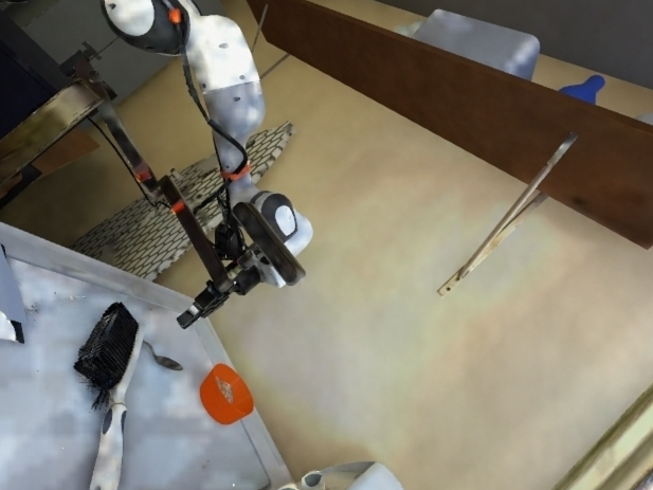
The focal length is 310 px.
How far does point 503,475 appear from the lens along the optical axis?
61.7 cm

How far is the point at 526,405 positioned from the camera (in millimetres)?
650

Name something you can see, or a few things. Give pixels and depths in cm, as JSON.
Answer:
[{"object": "orange bowl", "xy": [245, 398], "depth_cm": 68.0}, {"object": "control knob", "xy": [310, 482], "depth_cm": 51.2}]

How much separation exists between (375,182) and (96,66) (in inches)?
64.38

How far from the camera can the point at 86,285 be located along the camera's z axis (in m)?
0.587

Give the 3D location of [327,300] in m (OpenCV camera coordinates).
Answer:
(0.003, 0.155, 0.889)

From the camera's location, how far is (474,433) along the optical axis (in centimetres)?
65.8

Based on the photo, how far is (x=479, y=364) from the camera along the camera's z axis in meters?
0.706

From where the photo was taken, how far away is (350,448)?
28.31 inches

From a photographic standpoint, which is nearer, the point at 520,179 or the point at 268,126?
the point at 520,179

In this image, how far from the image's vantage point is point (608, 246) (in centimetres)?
72.3

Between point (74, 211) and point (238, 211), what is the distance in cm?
139.9

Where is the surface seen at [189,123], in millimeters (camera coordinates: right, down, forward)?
(-647, -577, 1490)

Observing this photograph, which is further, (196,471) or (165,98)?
(165,98)

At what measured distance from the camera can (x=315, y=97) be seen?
1.276 metres

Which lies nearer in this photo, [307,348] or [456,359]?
[456,359]

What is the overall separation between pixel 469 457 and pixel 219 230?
2.259ft

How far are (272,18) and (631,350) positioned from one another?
5.292 feet
